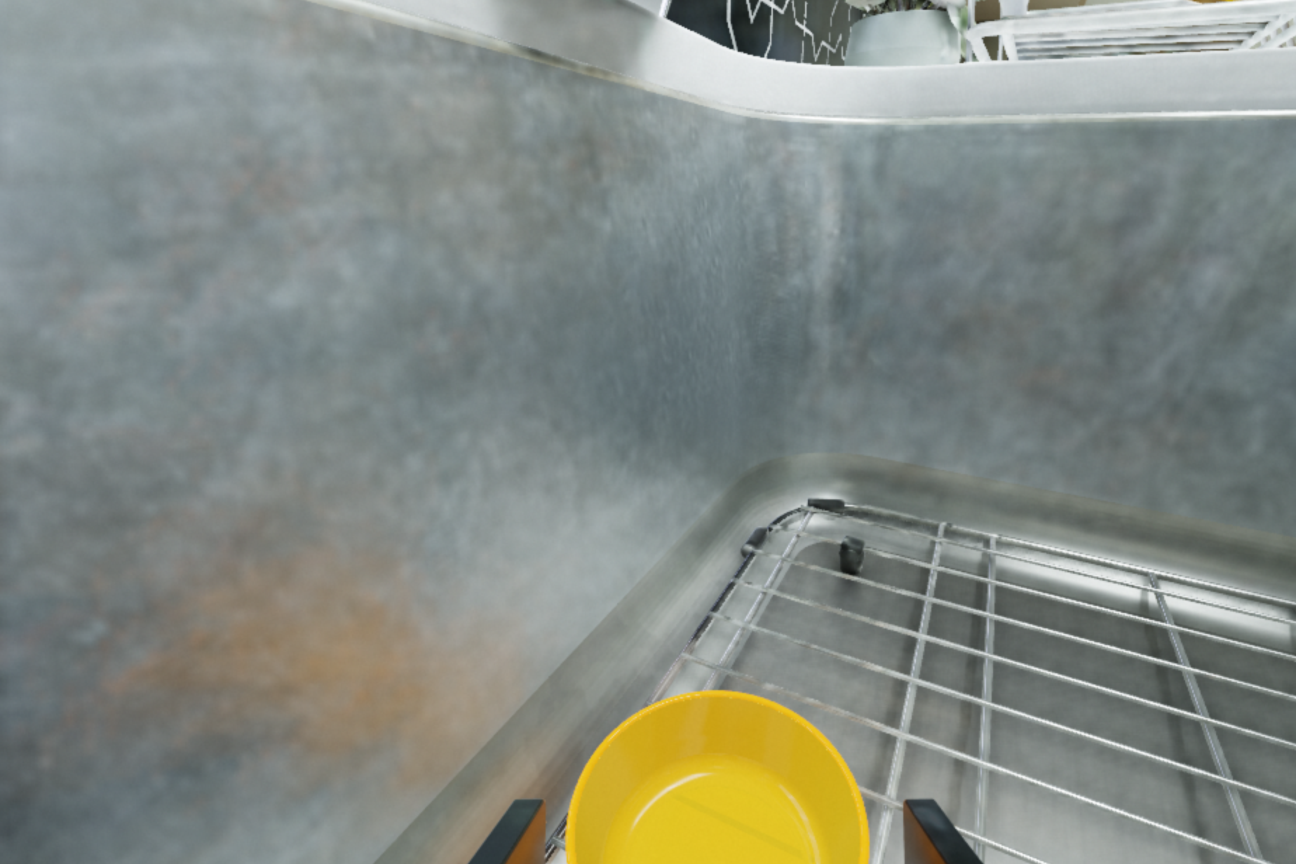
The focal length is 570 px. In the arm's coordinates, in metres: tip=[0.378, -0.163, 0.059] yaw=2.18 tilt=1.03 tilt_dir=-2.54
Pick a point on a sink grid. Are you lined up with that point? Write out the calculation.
Sink grid: pixel (852, 546)
Going straight down, the gripper lands at: (721, 861)
Error right in the image ≈ 0.068 m
Error up in the image ≈ 0.154 m
Image right, in the arm's axes = (cos(yaw), sin(yaw)) = (cos(2.18), sin(2.18)) = (-0.572, 0.820)
Image up, in the arm's axes = (-sin(yaw), cos(yaw)) = (-0.820, -0.572)
Move = error right × image right + error up × image up = 0.068 × (-0.572, 0.820) + 0.154 × (-0.820, -0.572) = (-0.165, -0.032) m
New position = tip + move = (0.378, -0.163) + (-0.165, -0.032) = (0.213, -0.195) m
Distance to move = √((-0.165)² + (-0.032)²) = 0.168 m
Lined up (within 0.02 m)? 0.168 ≥ 0.02, so no
